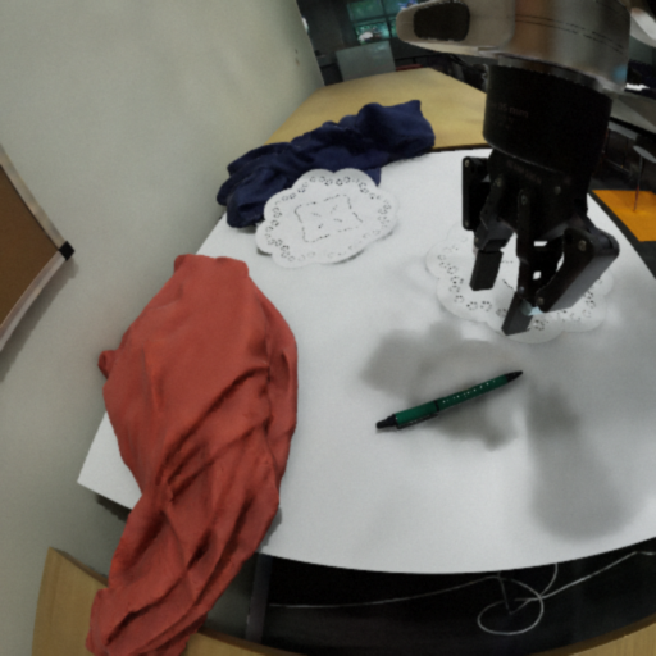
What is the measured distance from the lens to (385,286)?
1.294 feet

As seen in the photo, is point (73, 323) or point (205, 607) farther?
point (73, 323)

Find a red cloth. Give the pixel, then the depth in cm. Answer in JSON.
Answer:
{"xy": [221, 417], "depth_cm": 24.0}

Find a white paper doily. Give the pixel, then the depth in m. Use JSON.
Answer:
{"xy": [290, 226], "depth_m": 0.535}

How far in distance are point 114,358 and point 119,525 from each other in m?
0.28

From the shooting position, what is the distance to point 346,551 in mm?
212

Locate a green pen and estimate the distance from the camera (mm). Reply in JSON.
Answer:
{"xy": [461, 396], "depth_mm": 261}

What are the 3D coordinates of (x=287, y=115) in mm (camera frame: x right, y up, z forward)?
(-205, 1076, 1412)

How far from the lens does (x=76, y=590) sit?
0.21 metres

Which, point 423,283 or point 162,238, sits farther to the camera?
point 162,238

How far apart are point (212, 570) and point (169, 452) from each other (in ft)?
0.30

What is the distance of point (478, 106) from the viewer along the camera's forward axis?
859mm

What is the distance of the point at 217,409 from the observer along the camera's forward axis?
0.804 feet

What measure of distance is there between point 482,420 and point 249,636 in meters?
0.90

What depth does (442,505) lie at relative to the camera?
21.6cm

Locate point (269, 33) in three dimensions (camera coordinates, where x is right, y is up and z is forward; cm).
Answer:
(-31.3, 157.8, 123.5)

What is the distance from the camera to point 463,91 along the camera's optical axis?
1.07 metres

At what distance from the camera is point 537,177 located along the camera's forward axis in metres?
0.15

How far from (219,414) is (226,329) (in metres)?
0.10

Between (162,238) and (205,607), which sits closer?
(205,607)
